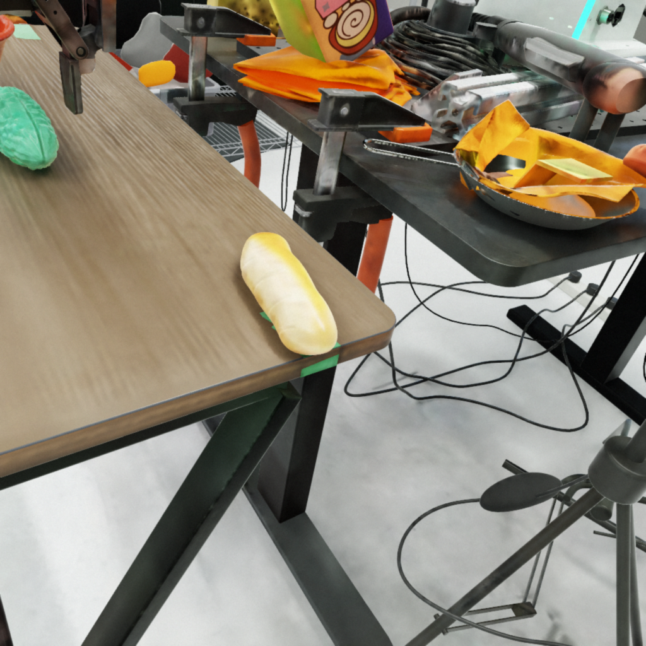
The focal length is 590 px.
I want to know how far the dark grey cylinder at (626, 81) is from the camera. Round it.
roughly 18 in

How far back from the spot at (55, 453) is the pan at (531, 206) along the optical axis? Round it.
roughly 6 in

Compute the depth of the yellow bread roll at (287, 309) in camera coordinates. Round it.
roughly 12 in

the depth at the bar clamp at (330, 202)? Round it.
roughly 19 in

how about the yellow block at (566, 169), is it farther than 30 in from the camera
nope

